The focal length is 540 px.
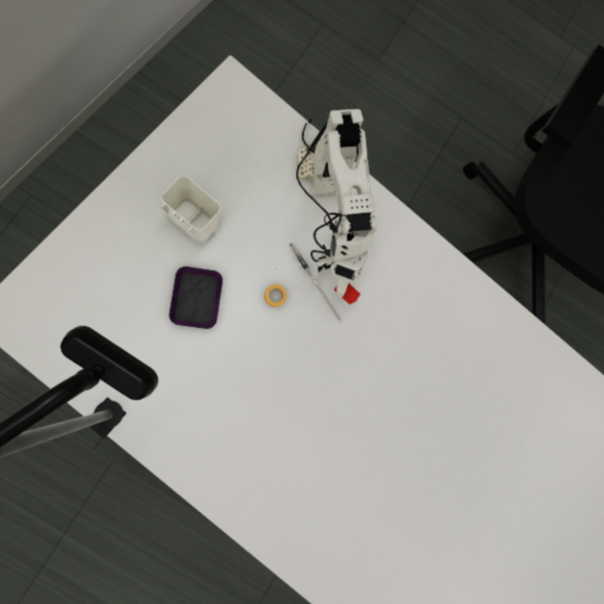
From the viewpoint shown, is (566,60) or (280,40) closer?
(280,40)

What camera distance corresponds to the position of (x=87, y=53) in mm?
1507

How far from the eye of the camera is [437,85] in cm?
195.9

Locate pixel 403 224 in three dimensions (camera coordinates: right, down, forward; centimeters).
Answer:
(20.4, -15.6, 108.2)

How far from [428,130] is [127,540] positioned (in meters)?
1.669

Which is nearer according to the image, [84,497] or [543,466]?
[543,466]

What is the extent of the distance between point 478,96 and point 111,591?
2.043 meters

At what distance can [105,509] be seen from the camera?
62.24 inches

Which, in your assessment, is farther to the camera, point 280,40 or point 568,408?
point 280,40

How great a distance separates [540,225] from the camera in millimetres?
1401

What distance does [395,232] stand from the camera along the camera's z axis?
1077mm

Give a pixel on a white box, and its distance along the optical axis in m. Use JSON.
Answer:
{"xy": [205, 212], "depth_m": 1.010}

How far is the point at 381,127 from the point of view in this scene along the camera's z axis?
6.231 feet

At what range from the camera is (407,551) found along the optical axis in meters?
0.990

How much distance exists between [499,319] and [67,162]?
139.1 cm

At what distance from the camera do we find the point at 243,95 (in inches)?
42.06

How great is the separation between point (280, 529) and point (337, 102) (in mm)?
1456

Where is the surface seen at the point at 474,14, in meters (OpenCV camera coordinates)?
(0.652, -1.087, 2.028)
